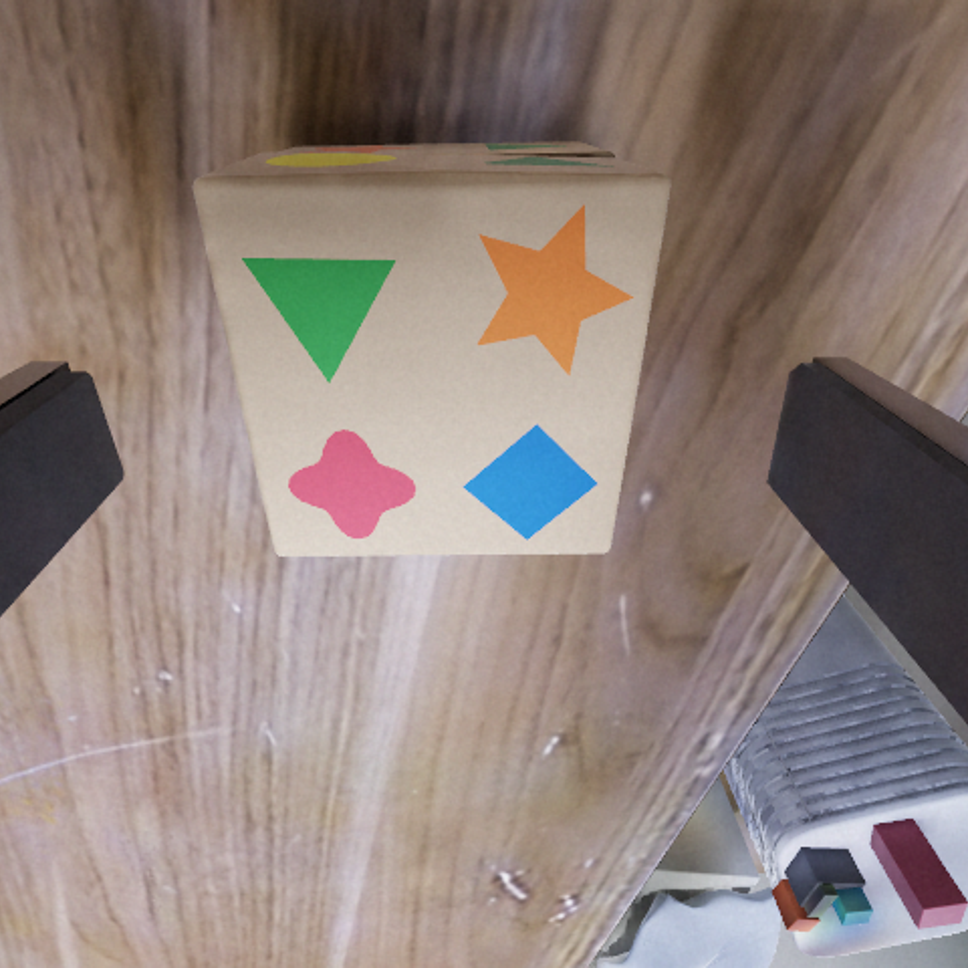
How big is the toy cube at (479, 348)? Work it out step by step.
Real size ≈ 4.9 cm
Opposite edges: (228, 351), (643, 347)
Apparent size = √((643 - 228)² + (351 - 347)²) = 415 px
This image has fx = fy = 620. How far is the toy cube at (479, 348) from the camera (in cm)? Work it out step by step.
Depth = focal length × real size / apparent size = 620 × 4.9 / 415 = 7.3 cm
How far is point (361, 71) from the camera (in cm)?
10.0
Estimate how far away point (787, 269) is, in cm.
11.9
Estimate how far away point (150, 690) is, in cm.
17.3
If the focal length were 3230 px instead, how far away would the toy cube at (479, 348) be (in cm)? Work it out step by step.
Depth = focal length × real size / apparent size = 3230 × 4.9 / 415 = 38.1 cm
